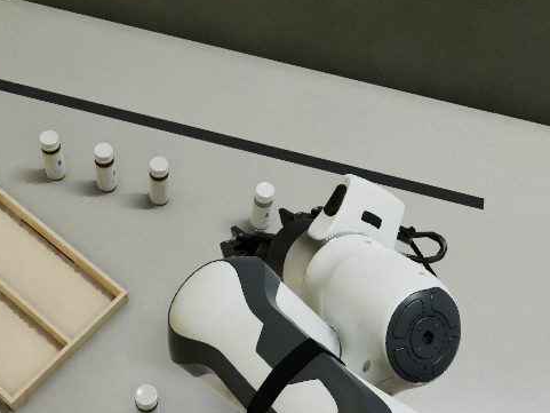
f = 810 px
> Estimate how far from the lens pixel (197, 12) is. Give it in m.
1.160m
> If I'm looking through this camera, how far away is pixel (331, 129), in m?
1.135m
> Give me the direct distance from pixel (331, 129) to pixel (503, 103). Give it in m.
0.257m
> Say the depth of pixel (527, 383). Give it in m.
0.955m
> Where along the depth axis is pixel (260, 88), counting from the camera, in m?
1.163m
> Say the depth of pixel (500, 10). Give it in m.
1.040m
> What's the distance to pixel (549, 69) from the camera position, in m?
1.100m
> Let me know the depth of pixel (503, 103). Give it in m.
1.171m
